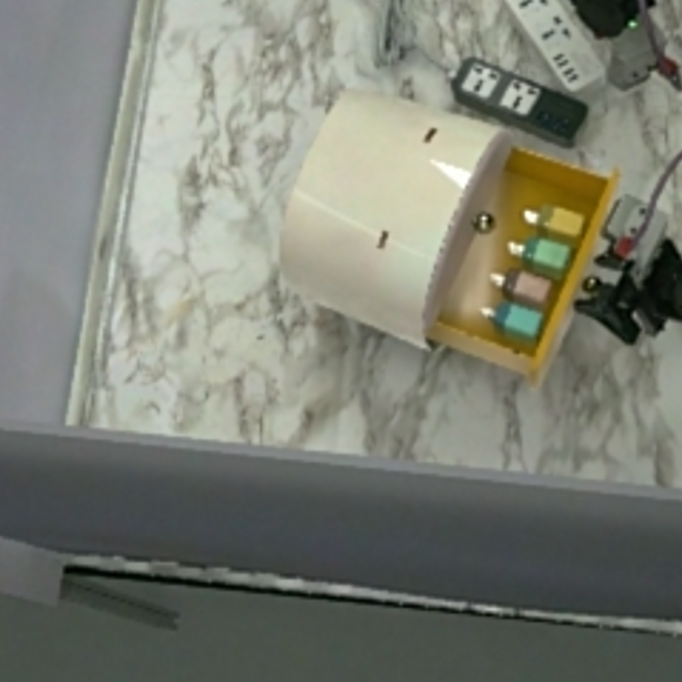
<question>From the camera, how far is the black power strip near [535, 118]? [meters] Roughly is fine.</question>
<answer>1.6</answer>
<question>Taking 0.45 m as the threshold, is the spot at [164, 463] beyond it from the camera?</question>
<answer>Yes</answer>
<question>camera to the spot at [360, 363] distance pls
[meters] Roughly is fine.</question>
<answer>1.6</answer>
<question>Need depth of the white power strip near [526, 7] from the camera. [meters] Roughly is fine.</question>
<answer>1.6</answer>
<question>Give me the range from the camera to the spot at [463, 395]. [meters] Roughly is fine.</question>
<answer>1.6</answer>
<question>I'm wondering how far the black power strip near [535, 118] is from the spot at [629, 395]. [meters] Roughly is fine.</question>
<answer>0.3</answer>
<question>I'd like the distance from the camera to the spot at [629, 395]. [meters] Roughly is fine.</question>
<answer>1.5</answer>
<question>For this image, determine the depth of the spot at [266, 343]. [meters] Roughly is fine.</question>
<answer>1.6</answer>
